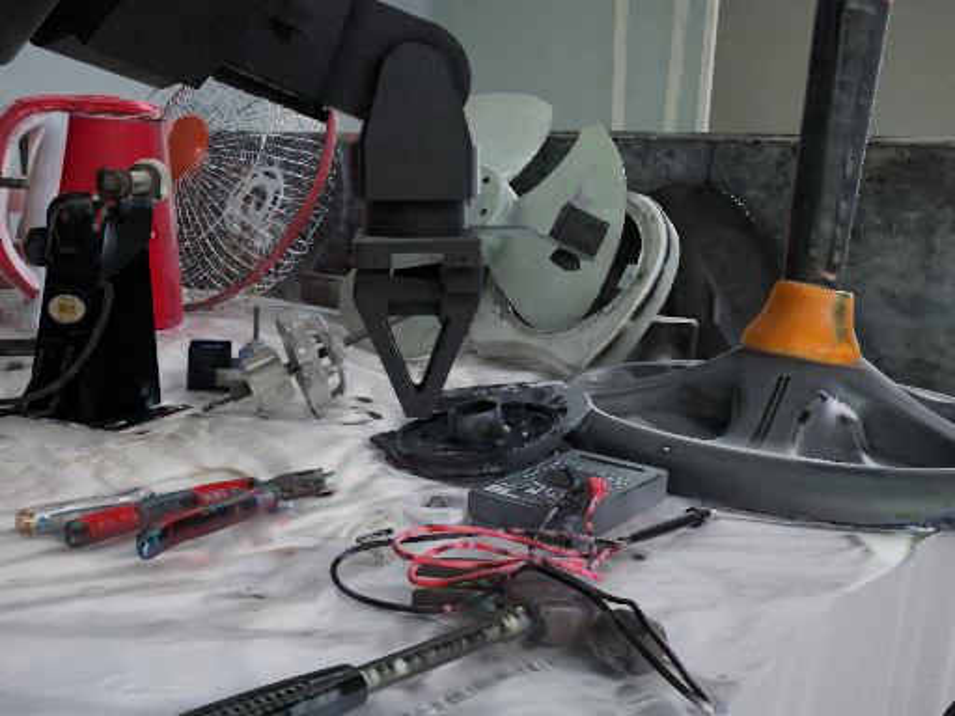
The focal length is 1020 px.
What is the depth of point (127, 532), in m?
0.545
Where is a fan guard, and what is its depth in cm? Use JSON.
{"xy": [295, 228], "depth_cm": 120.8}
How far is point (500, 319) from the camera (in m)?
1.079
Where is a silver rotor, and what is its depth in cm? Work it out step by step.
Location: (319, 396)
Edge pixels: (259, 351), (331, 407)
Size in the image = √((331 − 259)² + (407 − 351)²) = 91 px
True size ≈ 7.1 cm
Depth = focal length × true size ÷ size in the image = 1020 × 7.1 ÷ 91 = 79.6 cm
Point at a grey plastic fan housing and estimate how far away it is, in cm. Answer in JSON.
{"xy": [502, 327], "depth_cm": 107.1}
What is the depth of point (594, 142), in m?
1.072
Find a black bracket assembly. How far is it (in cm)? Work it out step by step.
Location: (109, 373)
Edge pixels: (85, 192), (107, 432)
Size in the image = √((107 − 85)² + (432 − 192)²) = 241 px
True size ≈ 18.4 cm
Depth = focal length × true size ÷ size in the image = 1020 × 18.4 ÷ 241 = 77.9 cm
